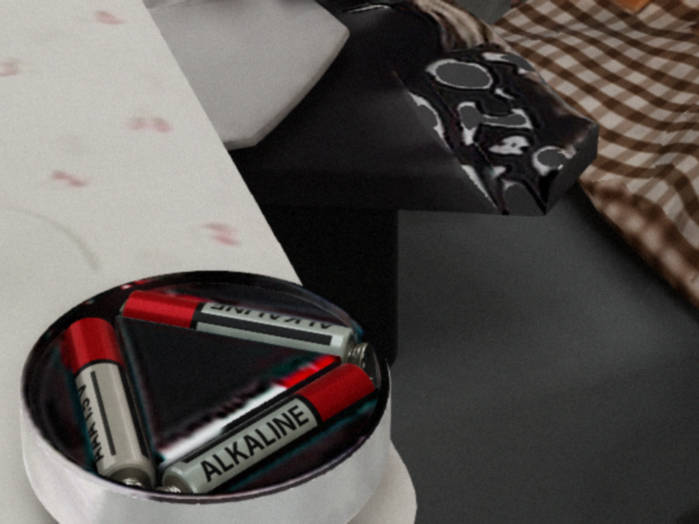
The depth of point (x=73, y=189) exceeds that of point (x=298, y=348) by 0.080 m.
Seen from the camera, the battery at (x=96, y=373) lies at a depth of 0.398 m.
The direct distance between point (x=68, y=522) and the battery at (x=96, y=373) works out to 0.028 m.
From the lens, point (x=689, y=54) is about 1.396 m away.
Going straight from point (x=551, y=74) to point (x=382, y=98) covers 0.264 m.
Along the camera's viewing axis, point (x=551, y=74) is 1.373 m out.
Of point (x=68, y=522) and point (x=382, y=98), the shallower in depth is point (x=68, y=522).
